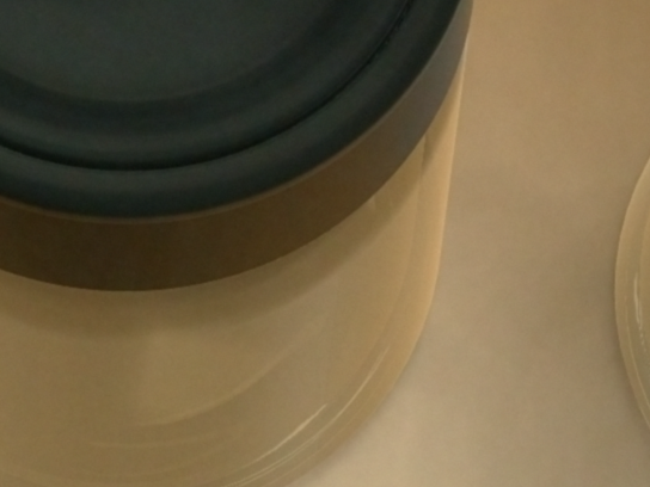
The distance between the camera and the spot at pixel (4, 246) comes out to 45.3 cm.
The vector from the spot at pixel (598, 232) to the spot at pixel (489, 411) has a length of 2.3 cm.
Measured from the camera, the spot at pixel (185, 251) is 45.0 cm away.
